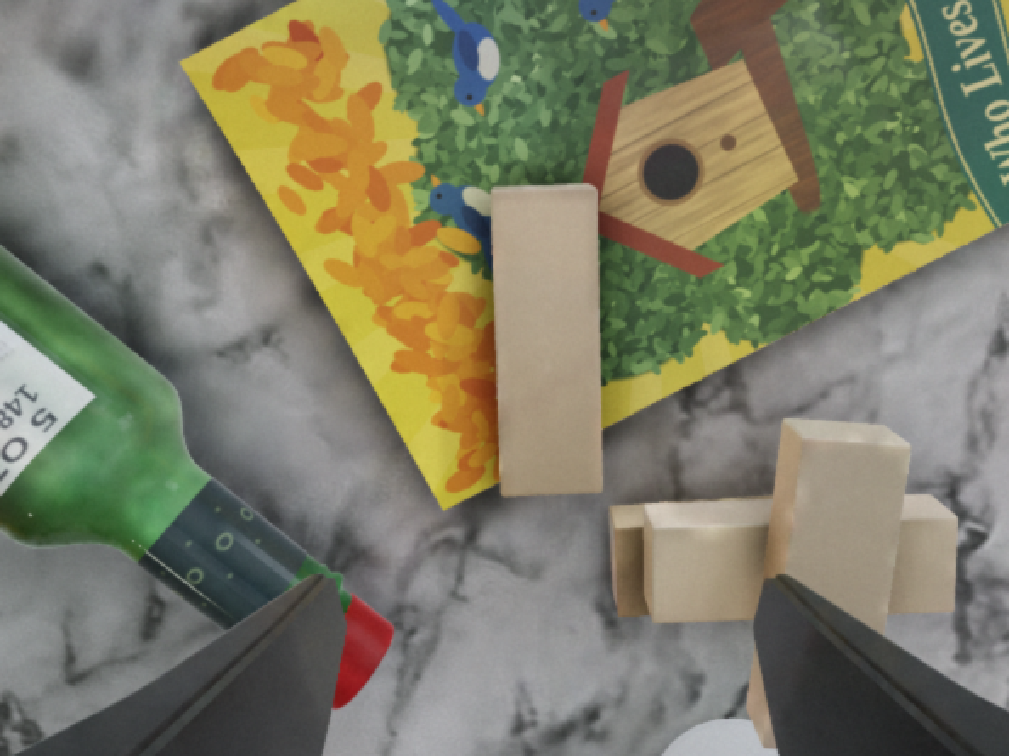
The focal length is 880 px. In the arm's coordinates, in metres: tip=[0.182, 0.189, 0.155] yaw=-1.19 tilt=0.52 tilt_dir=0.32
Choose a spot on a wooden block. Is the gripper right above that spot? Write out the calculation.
Wooden block: at (563, 415)
Going straight down, the gripper lands at: (531, 380)
Offset right in the picture ≈ 0.007 m
Offset up in the picture ≈ -0.008 m
Picture right, in the arm's axes = (cos(yaw), sin(yaw)) = (cos(-1.19), sin(-1.19)) = (0.372, -0.928)
Picture up, in the arm's axes = (-sin(yaw), cos(yaw)) = (0.928, 0.372)
Move = offset right × picture right + offset up × picture up = 0.007 × (0.372, -0.928) + (-0.008) × (0.928, 0.372) = (-0.005, -0.009) m
Target = tip + move = (0.182, 0.189) + (-0.005, -0.009) = (0.177, 0.180) m
Length of the move = √((-0.005)² + (-0.009)²) = 0.010 m
Lined up (within 0.02 m)? 0.010 < 0.02, so yes
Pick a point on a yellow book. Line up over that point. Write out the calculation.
Yellow book: at (702, 41)
Going straight down, the gripper lands at: (531, 380)
Offset right in the picture ≈ 0.043 m
Offset up in the picture ≈ 0.082 m
Picture right, in the arm's axes = (cos(yaw), sin(yaw)) = (cos(-1.19), sin(-1.19)) = (0.372, -0.928)
Picture up, in the arm's axes = (-sin(yaw), cos(yaw)) = (0.928, 0.372)
Move = offset right × picture right + offset up × picture up = 0.043 × (0.372, -0.928) + 0.082 × (0.928, 0.372) = (0.092, -0.009) m
Target = tip + move = (0.182, 0.189) + (0.092, -0.009) = (0.274, 0.180) m
Length of the move = √(0.092² + (-0.009)²) = 0.092 m
Lined up before moving (within 0.02 m)? 0.092 ≥ 0.02, so no
